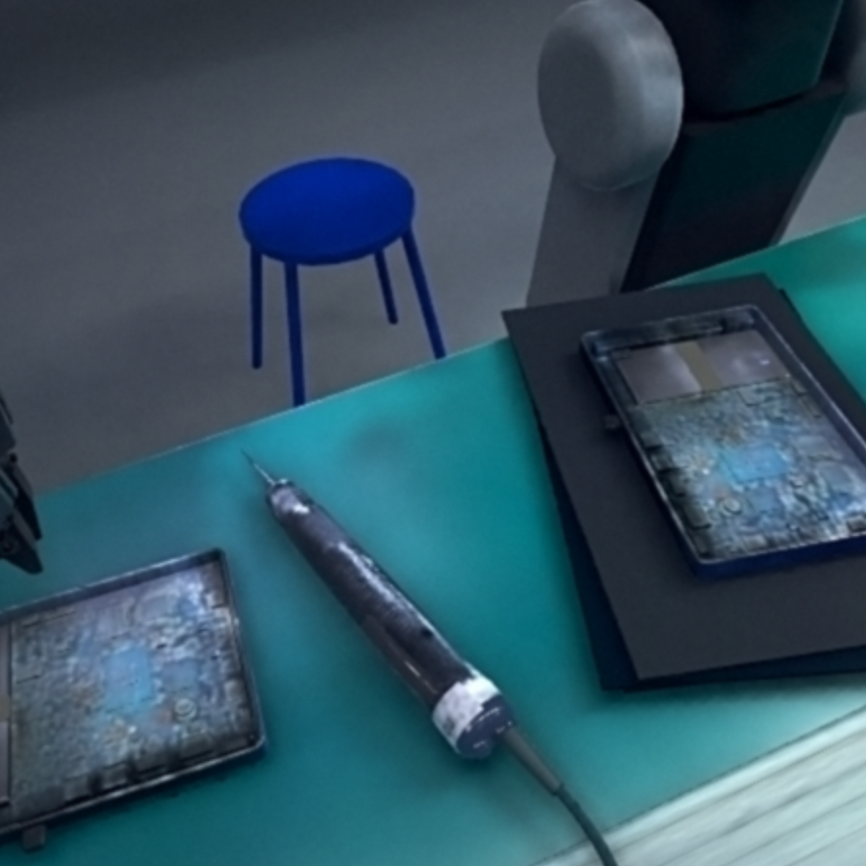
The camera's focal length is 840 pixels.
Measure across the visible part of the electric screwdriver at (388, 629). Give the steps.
Actual size ≈ 3.6 cm
Opposite edges: (370, 644), (418, 606)
Apparent size = sqrt((418 - 370)^2 + (644 - 606)^2) = 61 px
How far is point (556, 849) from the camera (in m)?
0.416
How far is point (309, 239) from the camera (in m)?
1.335
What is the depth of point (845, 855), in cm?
39.9
